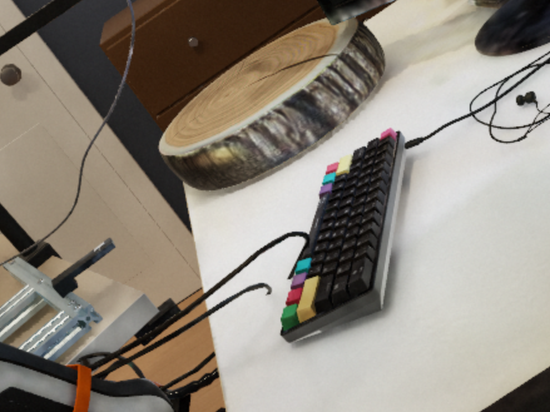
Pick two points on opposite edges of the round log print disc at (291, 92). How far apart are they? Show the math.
Physical span ≈ 34.9 cm
Opposite edges: (173, 172), (375, 37)
Span in the image = √((375 − 173)² + (172 − 37)²) = 243 px
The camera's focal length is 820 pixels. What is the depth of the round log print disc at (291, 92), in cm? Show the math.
Distance from the camera = focal length × physical span ÷ span in the image = 820 × 34.9 ÷ 243 = 117.8 cm
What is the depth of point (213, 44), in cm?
207.6
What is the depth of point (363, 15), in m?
2.122
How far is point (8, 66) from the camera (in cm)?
244.4
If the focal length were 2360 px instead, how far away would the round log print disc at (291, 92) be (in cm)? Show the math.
Distance from the camera = focal length × physical span ÷ span in the image = 2360 × 34.9 ÷ 243 = 338.9 cm
